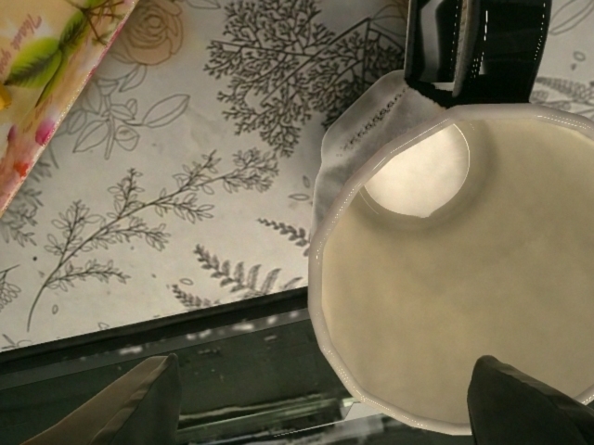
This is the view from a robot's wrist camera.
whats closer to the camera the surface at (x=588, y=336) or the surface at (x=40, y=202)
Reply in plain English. Of the surface at (x=588, y=336) and the surface at (x=40, y=202), the shallower in depth is the surface at (x=588, y=336).
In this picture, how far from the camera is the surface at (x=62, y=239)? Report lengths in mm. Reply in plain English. From where the picture was taken, the surface at (x=62, y=239) is about 266mm away.
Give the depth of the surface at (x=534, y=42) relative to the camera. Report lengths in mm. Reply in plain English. The surface at (x=534, y=42) sits 137mm from the camera.
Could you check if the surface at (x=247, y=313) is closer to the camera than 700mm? Yes.
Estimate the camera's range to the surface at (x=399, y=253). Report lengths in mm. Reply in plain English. Along the camera's viewing axis, the surface at (x=399, y=253) is 239mm out.
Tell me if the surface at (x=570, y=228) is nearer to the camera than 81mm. No.
